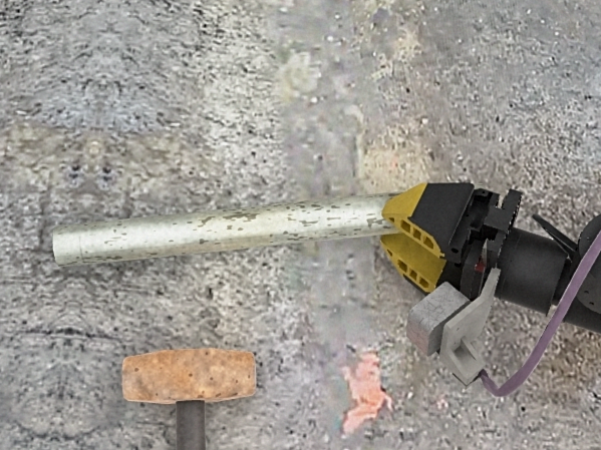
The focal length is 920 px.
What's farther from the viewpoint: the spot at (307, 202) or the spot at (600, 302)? the spot at (307, 202)
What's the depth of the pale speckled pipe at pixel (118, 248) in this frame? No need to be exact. approx. 73 cm
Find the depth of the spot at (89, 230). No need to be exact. approx. 74 cm
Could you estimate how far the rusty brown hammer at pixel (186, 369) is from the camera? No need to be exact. approx. 70 cm
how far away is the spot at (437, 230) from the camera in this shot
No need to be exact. approx. 69 cm
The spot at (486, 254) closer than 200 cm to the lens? yes
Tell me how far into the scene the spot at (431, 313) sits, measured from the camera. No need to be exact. approx. 66 cm
